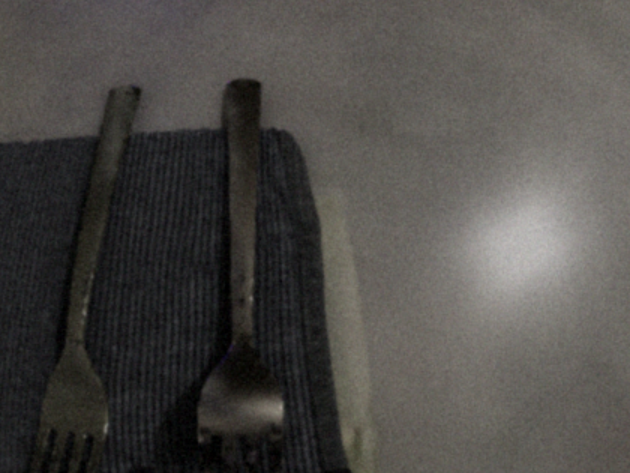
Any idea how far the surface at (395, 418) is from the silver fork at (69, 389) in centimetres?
11.1

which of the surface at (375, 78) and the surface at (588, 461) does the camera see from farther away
surface at (375, 78)

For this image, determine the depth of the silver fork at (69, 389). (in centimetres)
13.6

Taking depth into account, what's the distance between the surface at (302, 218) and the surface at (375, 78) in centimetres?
8.9

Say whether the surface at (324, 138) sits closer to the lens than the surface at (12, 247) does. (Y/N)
N

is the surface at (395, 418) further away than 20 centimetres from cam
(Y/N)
N

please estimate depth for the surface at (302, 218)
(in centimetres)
17.8

